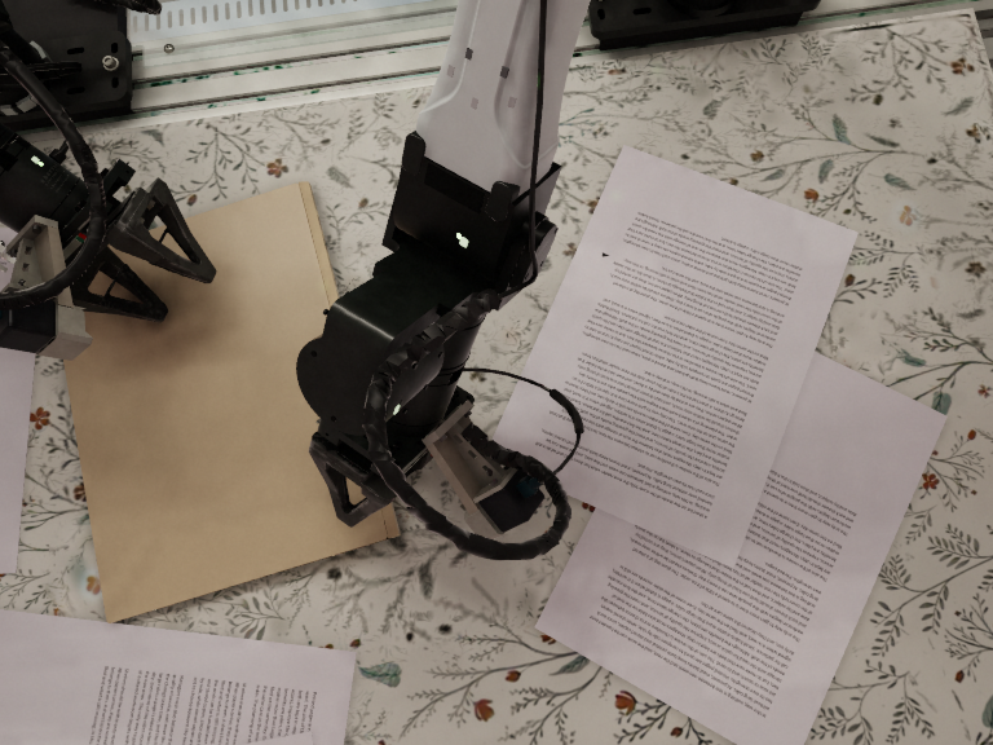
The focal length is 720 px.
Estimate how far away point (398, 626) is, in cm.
55.7
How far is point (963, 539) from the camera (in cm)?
55.2
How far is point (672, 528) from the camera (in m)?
0.56
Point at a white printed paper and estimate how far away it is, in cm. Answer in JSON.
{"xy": [864, 476], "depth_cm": 56.3}
